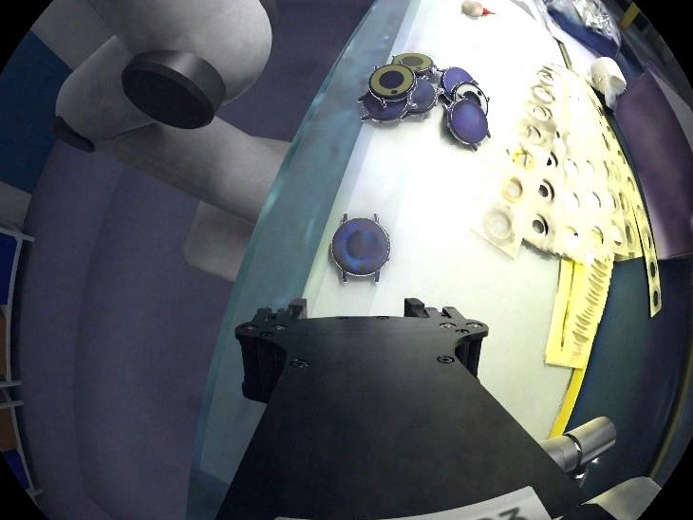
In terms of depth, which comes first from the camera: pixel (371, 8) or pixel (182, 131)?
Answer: Pixel (371, 8)
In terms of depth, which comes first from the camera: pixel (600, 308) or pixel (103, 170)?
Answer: Pixel (600, 308)
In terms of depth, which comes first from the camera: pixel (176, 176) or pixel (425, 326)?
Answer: Pixel (425, 326)
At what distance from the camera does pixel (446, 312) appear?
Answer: 12 cm
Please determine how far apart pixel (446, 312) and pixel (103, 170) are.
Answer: 197 cm
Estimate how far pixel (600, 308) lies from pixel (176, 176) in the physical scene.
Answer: 66 cm
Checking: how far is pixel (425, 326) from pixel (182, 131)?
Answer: 48 cm
